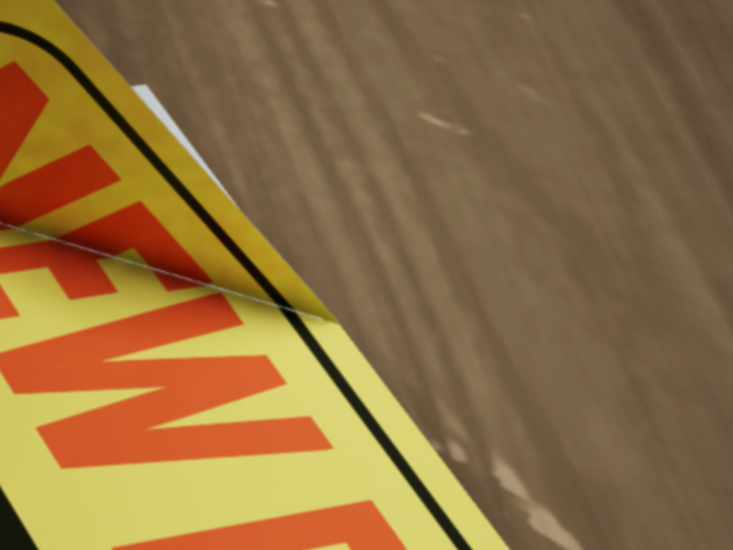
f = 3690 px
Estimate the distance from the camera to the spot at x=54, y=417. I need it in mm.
496 millimeters

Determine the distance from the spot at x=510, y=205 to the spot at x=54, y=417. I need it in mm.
97 millimeters

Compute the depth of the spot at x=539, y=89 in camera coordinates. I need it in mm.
593 millimeters

